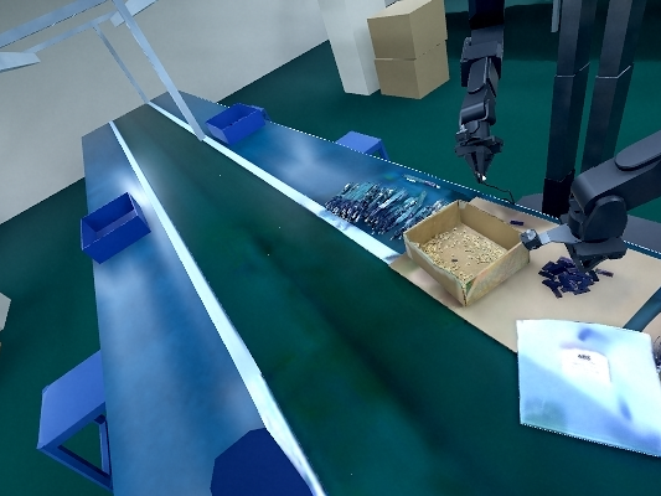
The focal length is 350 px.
From the camera's point of view, which is nearer: the cardboard sheet located at (491, 308) or the cardboard box located at (483, 233)? The cardboard sheet.
hey which is further back, pixel (151, 211) or the bag located at (562, 357) Pixel (151, 211).
In terms of distance to the camera, which is greater: pixel (581, 35) or pixel (92, 233)? Pixel (92, 233).
Distance from camera to pixel (443, 315): does it exceed 40 centimetres? Write 1 for yes and 0 for no. 1
Depth estimate for pixel (258, 347), please. 82.0 centimetres.
